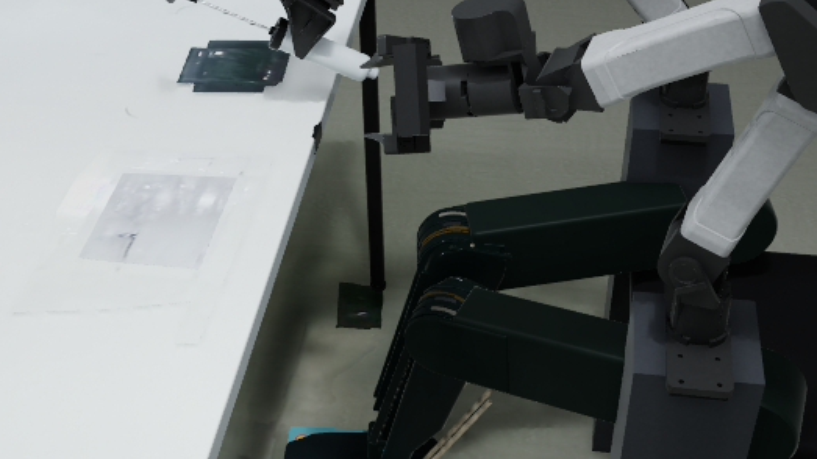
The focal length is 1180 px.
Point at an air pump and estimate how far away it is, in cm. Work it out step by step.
Pixel: (325, 56)
Opposite edges: (312, 47), (377, 74)
Apparent size = √((377 − 312)² + (74 − 47)²) = 70 px
Physical size ≈ 9.6 cm
Depth = focal length × physical size / apparent size = 1180 × 9.6 / 70 = 161.8 cm
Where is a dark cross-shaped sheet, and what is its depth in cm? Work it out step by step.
Pixel: (246, 69)
Opposite edges: (184, 65), (285, 67)
Apparent size = √((285 − 184)² + (67 − 65)²) = 101 px
Physical size ≈ 14.9 cm
Depth = focal length × physical size / apparent size = 1180 × 14.9 / 101 = 174.1 cm
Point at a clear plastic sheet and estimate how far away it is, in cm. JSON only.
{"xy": [180, 219], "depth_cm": 141.8}
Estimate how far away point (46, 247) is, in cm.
138.6
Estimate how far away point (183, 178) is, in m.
1.48
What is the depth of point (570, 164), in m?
2.80
